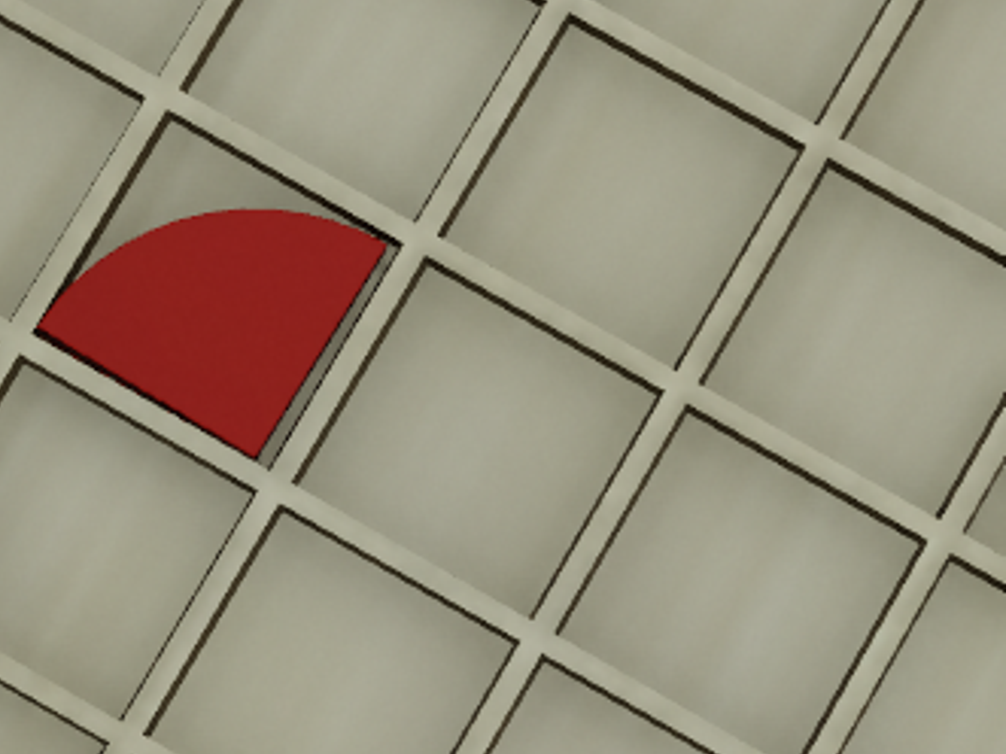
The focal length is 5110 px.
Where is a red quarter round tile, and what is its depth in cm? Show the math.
Position in the image: (162, 296)
Edges: (132, 240), (321, 354)
Span in pixels = √((321 - 132)² + (354 - 240)²) = 221 px
Physical span ≈ 2.1 cm
Depth = focal length × physical span / span in pixels = 5110 × 2.1 / 221 = 48.6 cm
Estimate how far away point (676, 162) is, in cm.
49.8
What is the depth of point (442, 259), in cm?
49.4
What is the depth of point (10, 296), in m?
0.496
